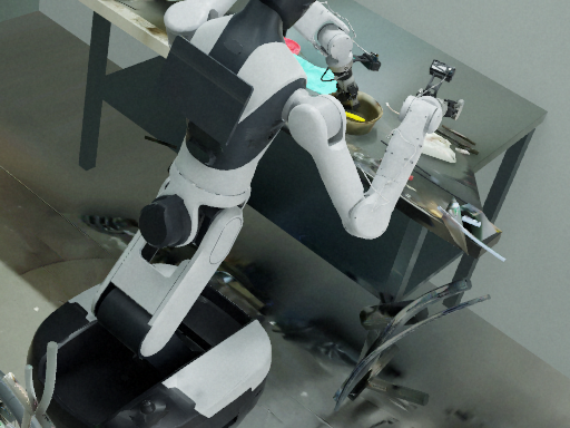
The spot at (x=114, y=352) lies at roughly 3.3 m from the camera.
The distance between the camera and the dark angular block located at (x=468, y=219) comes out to 2.8 m.
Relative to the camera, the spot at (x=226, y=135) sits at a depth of 2.6 m.
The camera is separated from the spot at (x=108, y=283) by 3.0 m.
